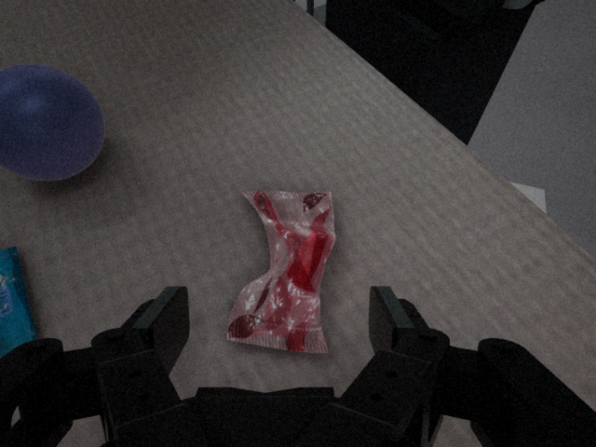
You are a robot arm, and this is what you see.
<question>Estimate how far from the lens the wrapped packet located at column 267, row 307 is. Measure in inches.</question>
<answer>8 in from the camera.</answer>
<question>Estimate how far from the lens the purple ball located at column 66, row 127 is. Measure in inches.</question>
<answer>8 in from the camera.</answer>
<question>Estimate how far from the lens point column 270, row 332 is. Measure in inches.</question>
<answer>8 in from the camera.</answer>
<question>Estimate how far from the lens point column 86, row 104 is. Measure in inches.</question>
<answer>9 in from the camera.</answer>
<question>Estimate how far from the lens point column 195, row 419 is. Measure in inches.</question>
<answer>3 in from the camera.</answer>
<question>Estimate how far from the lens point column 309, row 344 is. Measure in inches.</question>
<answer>8 in from the camera.</answer>
